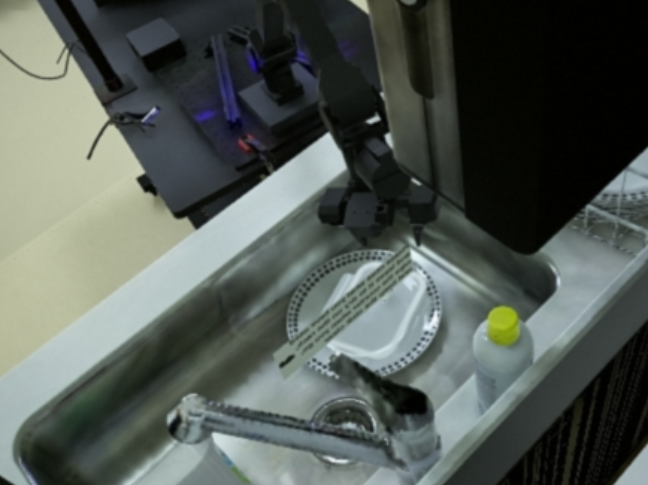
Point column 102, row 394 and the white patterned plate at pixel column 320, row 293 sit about 38.7 cm from each other.
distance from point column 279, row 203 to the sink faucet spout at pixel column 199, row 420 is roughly 51.0 cm
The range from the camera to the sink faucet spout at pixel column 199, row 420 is 73.0 cm.
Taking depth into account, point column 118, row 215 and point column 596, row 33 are 226.4 cm apart.
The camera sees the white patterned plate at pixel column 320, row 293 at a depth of 120.1 cm.
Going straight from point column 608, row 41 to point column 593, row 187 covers 14.3 cm.
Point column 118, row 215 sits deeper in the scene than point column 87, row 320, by 141.7 cm.
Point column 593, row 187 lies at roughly 55.5 cm from the camera.
